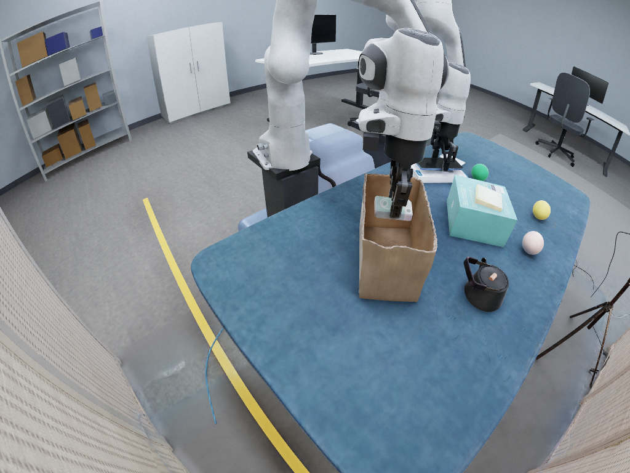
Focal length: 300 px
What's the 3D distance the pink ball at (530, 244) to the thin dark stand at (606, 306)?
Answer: 850 mm
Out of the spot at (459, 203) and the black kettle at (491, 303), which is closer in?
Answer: The black kettle at (491, 303)
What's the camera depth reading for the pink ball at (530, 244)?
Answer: 653 mm
